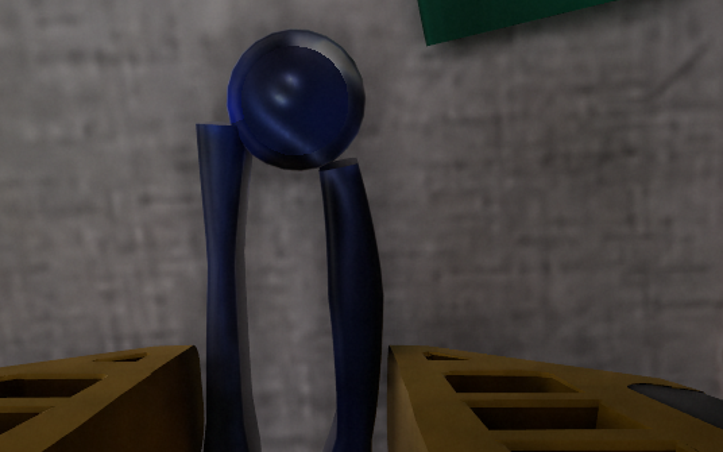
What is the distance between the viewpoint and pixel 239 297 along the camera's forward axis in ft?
0.241

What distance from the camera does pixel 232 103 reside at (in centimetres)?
6.6

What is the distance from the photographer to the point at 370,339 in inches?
2.82

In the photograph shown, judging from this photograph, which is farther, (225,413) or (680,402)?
(225,413)

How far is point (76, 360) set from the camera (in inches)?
2.62

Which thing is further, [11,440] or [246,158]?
[246,158]

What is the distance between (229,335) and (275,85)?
0.097 feet

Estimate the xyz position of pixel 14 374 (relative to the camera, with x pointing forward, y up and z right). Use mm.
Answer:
(59, -15, -35)

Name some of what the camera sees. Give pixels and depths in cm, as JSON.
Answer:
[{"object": "blue thread snips", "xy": [320, 87], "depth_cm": 6.5}]

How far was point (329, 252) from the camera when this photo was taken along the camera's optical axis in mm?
70

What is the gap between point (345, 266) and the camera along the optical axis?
0.229 feet

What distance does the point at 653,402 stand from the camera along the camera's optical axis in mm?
48

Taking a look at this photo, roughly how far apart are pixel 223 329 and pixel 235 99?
2.7cm

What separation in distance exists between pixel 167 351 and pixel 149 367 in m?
0.011

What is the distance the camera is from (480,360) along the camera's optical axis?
6.8 centimetres

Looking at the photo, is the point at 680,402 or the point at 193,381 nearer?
the point at 680,402

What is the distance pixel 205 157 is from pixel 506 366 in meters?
0.040

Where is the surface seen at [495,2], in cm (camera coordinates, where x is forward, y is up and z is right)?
(8.8, 3.2, 1.9)
